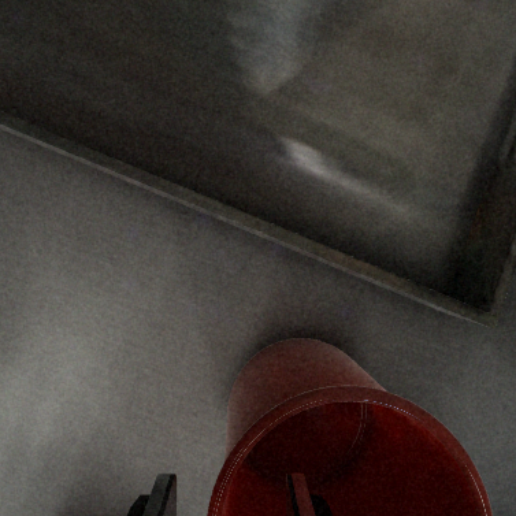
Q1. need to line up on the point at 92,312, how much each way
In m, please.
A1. Left: 0.080 meters, up: 0.058 meters

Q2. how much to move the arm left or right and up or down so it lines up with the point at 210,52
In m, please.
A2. Left: 0.014 meters, up: 0.209 meters

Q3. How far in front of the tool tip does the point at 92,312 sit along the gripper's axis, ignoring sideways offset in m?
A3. 0.053 meters

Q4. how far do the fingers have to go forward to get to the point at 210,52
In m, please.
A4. 0.048 meters

